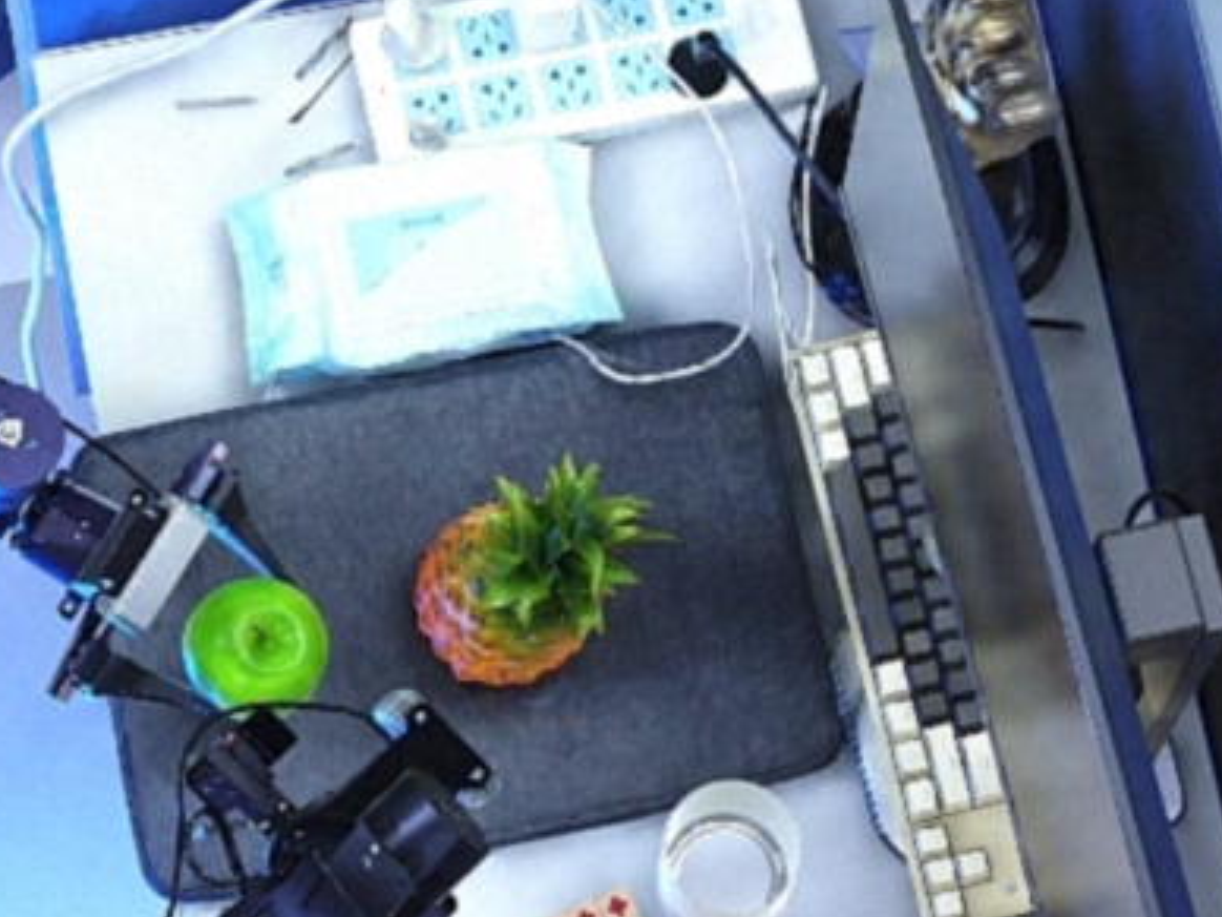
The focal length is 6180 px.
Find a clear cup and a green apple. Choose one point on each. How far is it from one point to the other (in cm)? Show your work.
Clear cup: at (713, 874), depth: about 356.2 cm
Green apple: at (278, 647), depth: about 345.1 cm
Gap in the image plane: about 28.5 cm
Depth gap = 356.2 - 345.1 = 11.1 cm
Total distance = sqrt(gap in the image plane^2 + depth gap^2) = sqrt(28.5^2 + 11.1^2) = 30.6 cm
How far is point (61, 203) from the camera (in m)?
3.692
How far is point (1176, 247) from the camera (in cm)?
342.6
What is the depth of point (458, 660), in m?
3.539
